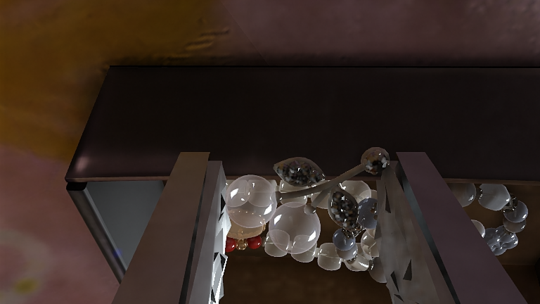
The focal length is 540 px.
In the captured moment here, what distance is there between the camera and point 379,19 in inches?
5.74

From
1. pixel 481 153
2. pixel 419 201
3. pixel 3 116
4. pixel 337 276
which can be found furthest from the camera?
pixel 337 276

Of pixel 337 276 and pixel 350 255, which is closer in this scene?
pixel 350 255

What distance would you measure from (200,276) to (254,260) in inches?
6.54

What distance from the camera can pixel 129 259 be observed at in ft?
0.509

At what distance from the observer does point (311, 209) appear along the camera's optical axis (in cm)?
8.2

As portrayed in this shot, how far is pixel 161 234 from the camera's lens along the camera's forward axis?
6.4cm

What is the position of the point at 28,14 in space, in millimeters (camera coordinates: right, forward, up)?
(-63, 139, 36)

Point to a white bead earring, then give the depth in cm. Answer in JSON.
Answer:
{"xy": [299, 218], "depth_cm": 8.0}

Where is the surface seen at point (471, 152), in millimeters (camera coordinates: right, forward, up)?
(45, 120, 0)

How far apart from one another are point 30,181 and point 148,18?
0.080 meters

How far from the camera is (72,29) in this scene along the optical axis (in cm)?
14.3

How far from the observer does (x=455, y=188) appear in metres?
0.168

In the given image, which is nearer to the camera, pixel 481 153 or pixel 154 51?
pixel 481 153

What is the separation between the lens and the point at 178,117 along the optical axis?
135 mm

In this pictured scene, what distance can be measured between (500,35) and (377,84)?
0.119 ft

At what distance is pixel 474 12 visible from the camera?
0.141 meters

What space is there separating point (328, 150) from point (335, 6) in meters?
0.045
